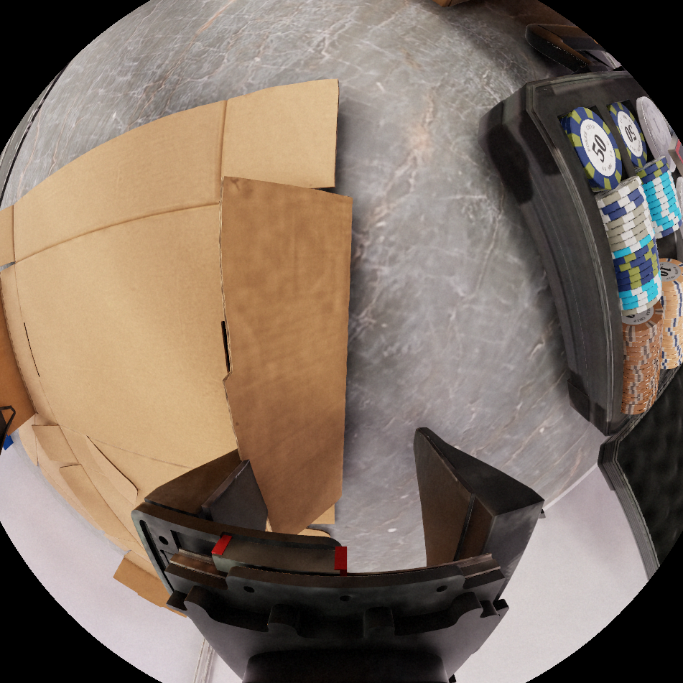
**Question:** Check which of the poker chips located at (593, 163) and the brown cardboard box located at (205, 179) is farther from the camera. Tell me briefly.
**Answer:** That's the brown cardboard box.

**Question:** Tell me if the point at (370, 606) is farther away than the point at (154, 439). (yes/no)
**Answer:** no

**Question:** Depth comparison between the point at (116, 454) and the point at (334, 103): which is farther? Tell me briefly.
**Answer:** The point at (116, 454) is further.

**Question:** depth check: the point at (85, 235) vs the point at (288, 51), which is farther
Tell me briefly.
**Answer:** That would be the point at (85, 235).

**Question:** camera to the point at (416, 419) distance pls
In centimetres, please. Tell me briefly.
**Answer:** About 15.7 cm from the camera.

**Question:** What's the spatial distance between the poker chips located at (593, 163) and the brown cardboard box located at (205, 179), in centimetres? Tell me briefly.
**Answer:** About 17.7 cm.

